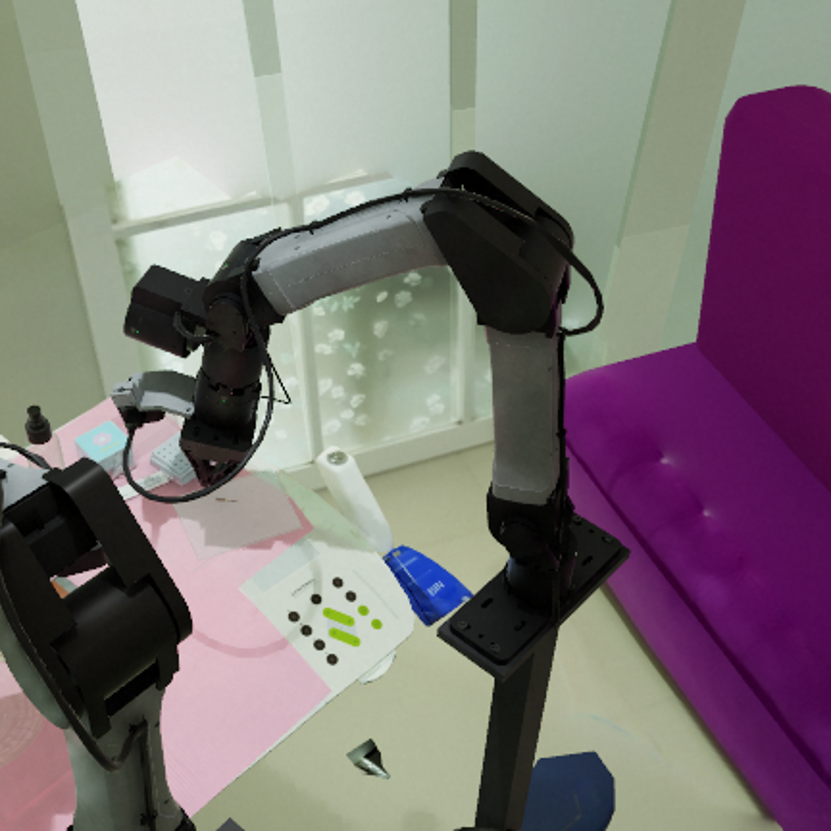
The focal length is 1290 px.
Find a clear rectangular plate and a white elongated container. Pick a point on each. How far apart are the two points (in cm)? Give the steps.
Clear rectangular plate: pixel (243, 524), depth ~ 132.1 cm
White elongated container: pixel (370, 522), depth ~ 140.5 cm
Gap in the image plane ~ 12.9 cm
Depth gap = 140.5 - 132.1 = 8.4 cm
Straight-line distance = sqrt(gap in the image plane**2 + depth gap**2) = sqrt(12.9**2 + 8.4**2) = 15.4 cm
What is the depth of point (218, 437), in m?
1.203
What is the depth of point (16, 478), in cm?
75.0
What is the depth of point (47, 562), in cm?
73.8
